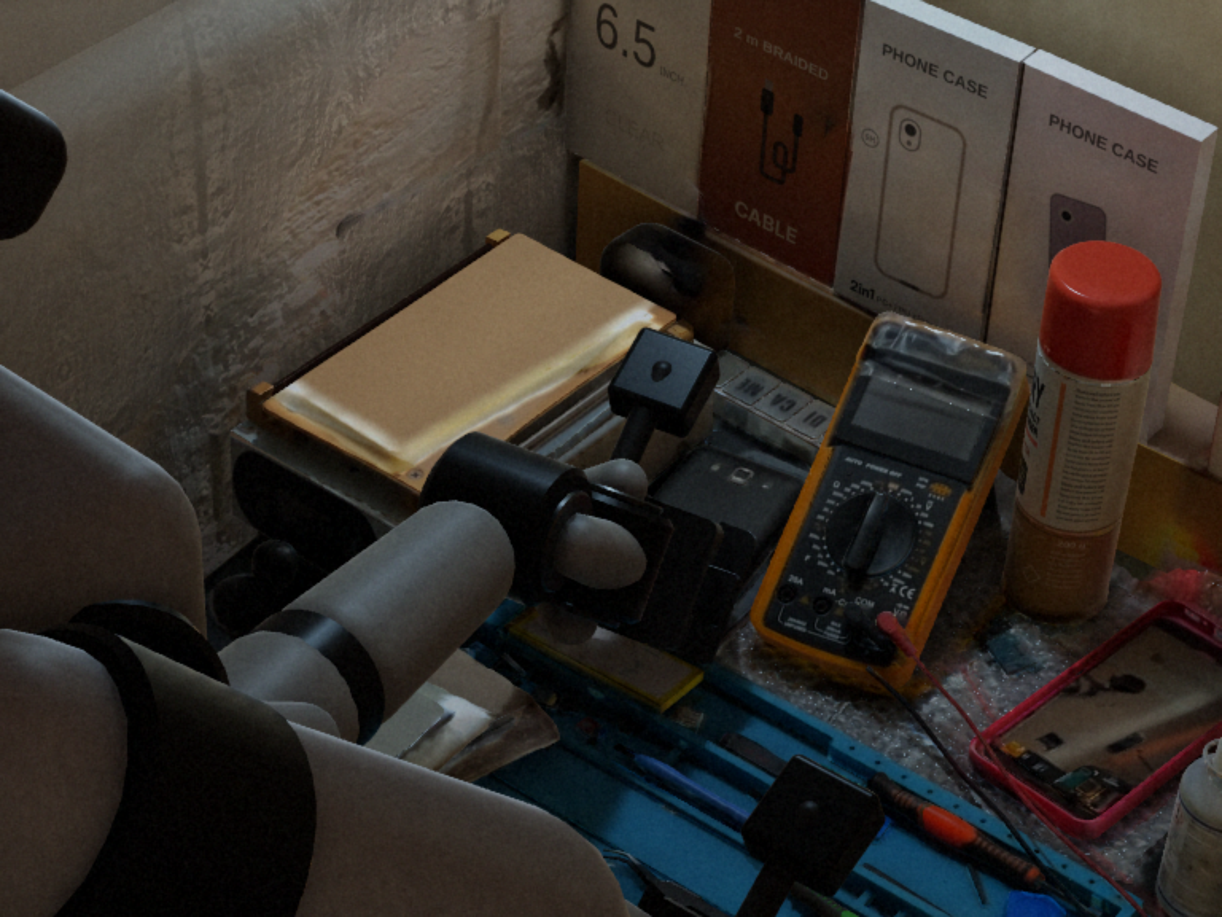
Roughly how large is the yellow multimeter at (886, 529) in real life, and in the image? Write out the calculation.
True span ≈ 18.6 cm
Edge pixels: (827, 670), (967, 336)
Span in pixels = sqrt((967 - 827)^2 + (670 - 336)^2) = 362 px
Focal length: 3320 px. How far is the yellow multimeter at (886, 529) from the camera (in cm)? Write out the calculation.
Distance from the camera = focal length * true span / span in pixels = 3320 * 18.6 / 362 = 170.6 cm
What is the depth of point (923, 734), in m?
1.632
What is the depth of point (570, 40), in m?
1.836
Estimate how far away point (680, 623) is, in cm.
158.0
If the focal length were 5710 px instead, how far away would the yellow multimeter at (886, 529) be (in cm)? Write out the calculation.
Distance from the camera = focal length * true span / span in pixels = 5710 * 18.6 / 362 = 293.4 cm
